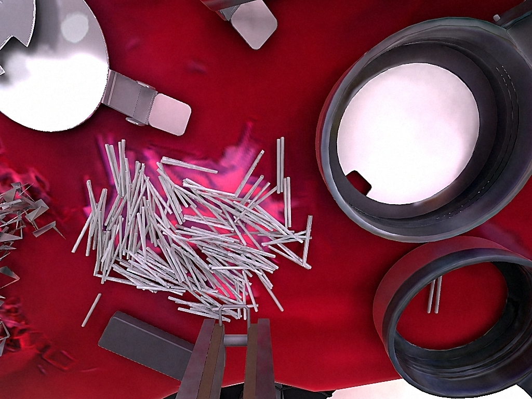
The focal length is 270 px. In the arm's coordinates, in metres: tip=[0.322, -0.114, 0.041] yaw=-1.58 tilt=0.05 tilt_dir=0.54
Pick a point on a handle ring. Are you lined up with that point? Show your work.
Handle ring: pixel (509, 367)
Going straight down, the gripper lands at: (248, 274)
Error right in the image ≈ 0.120 m
Error up in the image ≈ -0.037 m
Image right, in the arm's axes = (cos(yaw), sin(yaw)) = (cos(-1.58), sin(-1.58)) = (-0.009, -1.000)
Image up, in the arm's axes = (-sin(yaw), cos(yaw)) = (1.000, -0.009)
Move = error right × image right + error up × image up = 0.120 × (-0.009, -1.000) + (-0.037) × (1.000, -0.009) = (-0.038, -0.120) m
Goal = tip + move = (0.322, -0.114) + (-0.038, -0.120) = (0.284, -0.234) m
Length of the move = √((-0.038)² + (-0.120)²) = 0.126 m
Lined up (within 0.02 m)? 0.126 ≥ 0.02, so no
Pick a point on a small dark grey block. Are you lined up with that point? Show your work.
Small dark grey block: pixel (162, 354)
Going straight down, the gripper lands at: (248, 274)
Error right in the image ≈ -0.045 m
Error up in the image ≈ -0.042 m
Image right, in the arm's axes = (cos(yaw), sin(yaw)) = (cos(-1.58), sin(-1.58)) = (-0.009, -1.000)
Image up, in the arm's axes = (-sin(yaw), cos(yaw)) = (1.000, -0.009)
Move = error right × image right + error up × image up = -0.045 × (-0.009, -1.000) + (-0.042) × (1.000, -0.009) = (-0.042, 0.045) m
Goal = tip + move = (0.322, -0.114) + (-0.042, 0.045) = (0.280, -0.069) m
Length of the move = √((-0.042)² + 0.045²) = 0.062 m
Lined up (within 0.02 m)? 0.062 ≥ 0.02, so no
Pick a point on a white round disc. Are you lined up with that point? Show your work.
White round disc: pixel (455, 85)
Going straight down, the gripper lands at: (248, 274)
Error right in the image ≈ 0.080 m
Error up in the image ≈ 0.084 m
Image right, in the arm's axes = (cos(yaw), sin(yaw)) = (cos(-1.58), sin(-1.58)) = (-0.009, -1.000)
Image up, in the arm's axes = (-sin(yaw), cos(yaw)) = (1.000, -0.009)
Move = error right × image right + error up × image up = 0.080 × (-0.009, -1.000) + 0.084 × (1.000, -0.009) = (0.083, -0.081) m
Goal = tip + move = (0.322, -0.114) + (0.083, -0.081) = (0.405, -0.195) m
Length of the move = √(0.083² + (-0.081)²) = 0.116 m
Lined up (within 0.02 m)? 0.116 ≥ 0.02, so no
